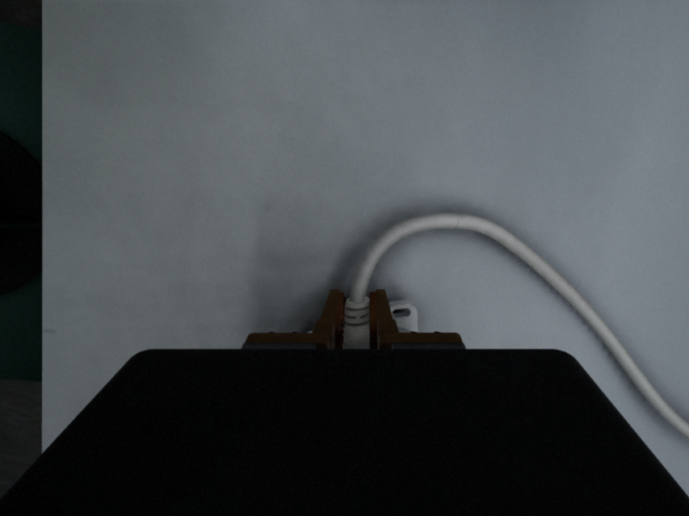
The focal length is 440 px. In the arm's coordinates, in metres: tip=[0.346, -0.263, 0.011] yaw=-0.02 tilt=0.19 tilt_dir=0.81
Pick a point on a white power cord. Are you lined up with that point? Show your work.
White power cord: at (583, 310)
Spot straight below the gripper: (354, 293)
Gap right in the picture ≈ 0.120 m
Gap up in the picture ≈ -0.013 m
Picture right, in the arm's axes = (cos(yaw), sin(yaw)) = (cos(-0.02), sin(-0.02)) = (1.000, -0.020)
Picture up, in the arm's axes = (-sin(yaw), cos(yaw)) = (0.020, 1.000)
Move = gap right × picture right + gap up × picture up = 0.120 × (1.000, -0.020) + (-0.013) × (0.020, 1.000) = (0.120, -0.015) m
Target = tip + move = (0.346, -0.263) + (0.120, -0.015) = (0.466, -0.278) m
Length of the move = √(0.120² + (-0.015)²) = 0.121 m
Lined up (within 0.02 m)? 0.121 ≥ 0.02, so no
